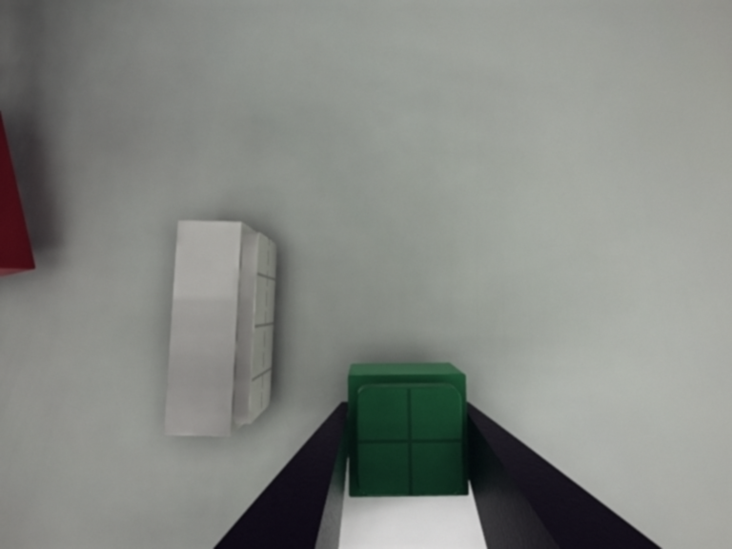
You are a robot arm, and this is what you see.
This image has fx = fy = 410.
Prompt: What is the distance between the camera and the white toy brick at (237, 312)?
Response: 12.2 cm

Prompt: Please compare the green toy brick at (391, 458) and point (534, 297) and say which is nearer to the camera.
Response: the green toy brick at (391, 458)

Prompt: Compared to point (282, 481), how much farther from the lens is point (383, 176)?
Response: 7.8 cm

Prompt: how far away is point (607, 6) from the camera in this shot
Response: 16.3 cm

